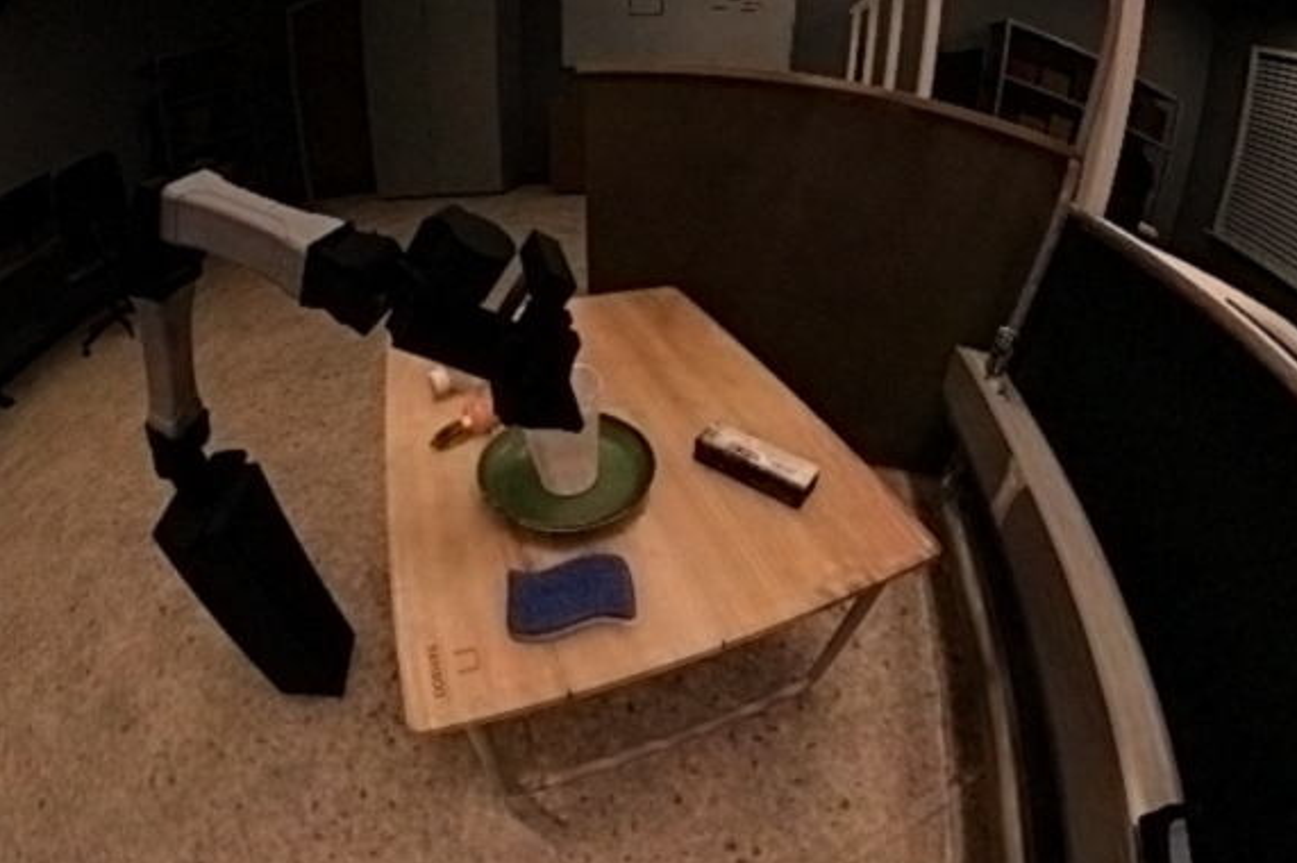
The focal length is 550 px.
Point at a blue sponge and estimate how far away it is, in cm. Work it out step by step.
Position in the image: (573, 591)
Opposite edges: (507, 608), (633, 587)
Span in the image = √((633 − 507)² + (608 − 587)²) = 128 px
Actual span ≈ 11.8 cm
Depth = focal length × actual span / span in the image = 550 × 11.8 / 128 = 50.7 cm
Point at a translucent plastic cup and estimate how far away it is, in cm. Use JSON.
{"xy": [564, 457], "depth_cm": 56.0}
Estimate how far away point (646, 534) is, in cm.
57.8
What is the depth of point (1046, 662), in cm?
54.9
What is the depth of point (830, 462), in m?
0.682
